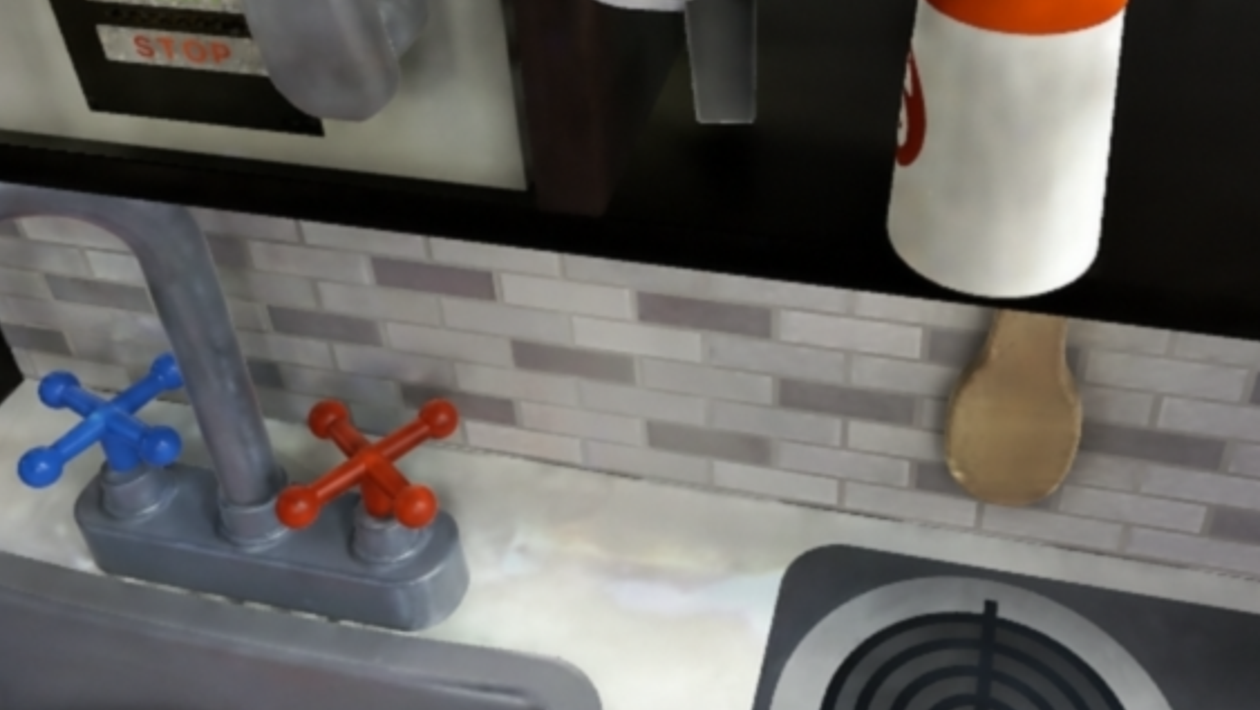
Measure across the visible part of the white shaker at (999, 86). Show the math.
Actual size ≈ 3.0 cm
Opposite edges: (906, 75), (1114, 100)
Apparent size = √((1114 − 906)² + (100 − 75)²) = 209 px
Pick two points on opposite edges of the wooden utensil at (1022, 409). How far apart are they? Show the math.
Actual size ≈ 3.7 cm
Opposite edges: (949, 400), (1080, 417)
Apparent size = √((1080 − 949)² + (417 − 400)²) = 132 px
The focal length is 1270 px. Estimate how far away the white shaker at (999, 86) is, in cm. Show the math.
Distance from the camera = focal length × actual size ÷ apparent size = 1270 × 3.0 ÷ 209 = 18.2 cm
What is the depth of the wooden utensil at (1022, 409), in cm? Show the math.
Distance from the camera = focal length × actual size ÷ apparent size = 1270 × 3.7 ÷ 132 = 35.6 cm
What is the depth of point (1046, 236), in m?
0.19
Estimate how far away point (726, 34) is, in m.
0.14
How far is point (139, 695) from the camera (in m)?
0.42
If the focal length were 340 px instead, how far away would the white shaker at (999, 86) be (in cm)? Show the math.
Distance from the camera = focal length × actual size ÷ apparent size = 340 × 3.0 ÷ 209 = 4.9 cm
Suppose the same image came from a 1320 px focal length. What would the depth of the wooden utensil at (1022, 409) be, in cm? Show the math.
Distance from the camera = focal length × actual size ÷ apparent size = 1320 × 3.7 ÷ 132 = 37.0 cm
